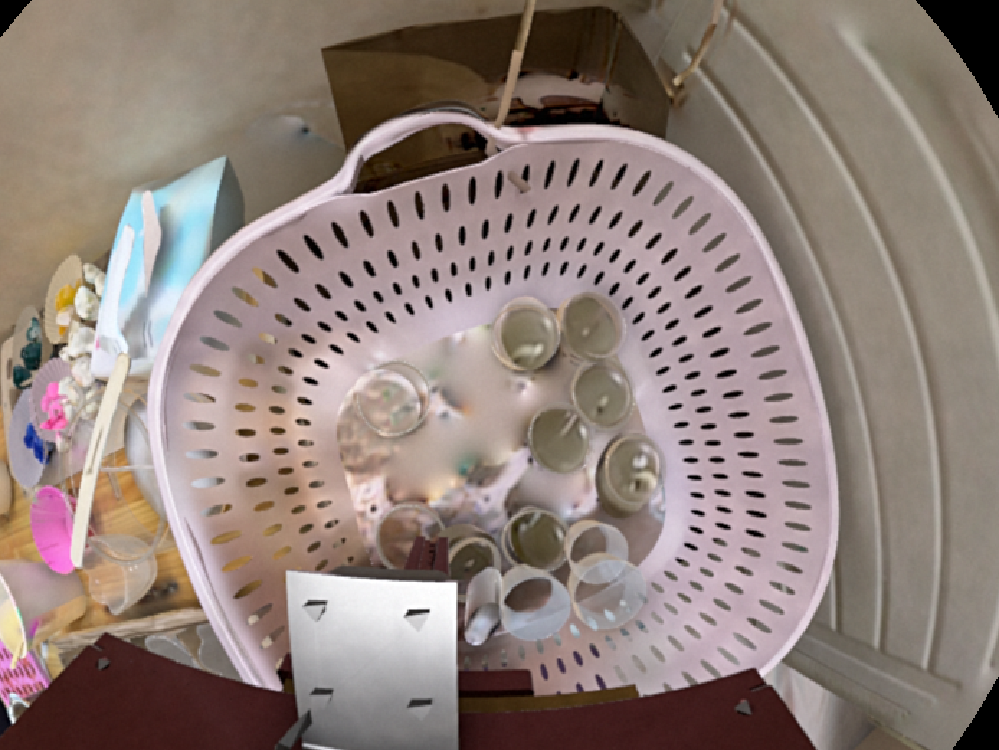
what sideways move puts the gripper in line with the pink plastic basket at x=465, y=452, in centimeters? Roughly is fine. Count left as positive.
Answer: -1
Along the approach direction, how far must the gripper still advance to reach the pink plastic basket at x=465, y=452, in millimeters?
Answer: 104
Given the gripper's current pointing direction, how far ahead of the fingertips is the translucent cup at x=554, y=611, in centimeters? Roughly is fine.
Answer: 7
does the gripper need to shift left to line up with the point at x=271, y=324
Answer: Yes.
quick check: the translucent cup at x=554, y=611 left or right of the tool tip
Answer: right
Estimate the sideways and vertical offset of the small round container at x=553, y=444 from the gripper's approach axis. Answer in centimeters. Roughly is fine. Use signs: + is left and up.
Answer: -6, 2
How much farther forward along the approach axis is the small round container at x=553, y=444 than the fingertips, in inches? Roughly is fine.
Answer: 4
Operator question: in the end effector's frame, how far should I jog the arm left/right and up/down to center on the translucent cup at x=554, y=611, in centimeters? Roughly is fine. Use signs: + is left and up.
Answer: -7, -9
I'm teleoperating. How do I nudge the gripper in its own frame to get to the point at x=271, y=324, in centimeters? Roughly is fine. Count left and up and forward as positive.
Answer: 9, 9, 5
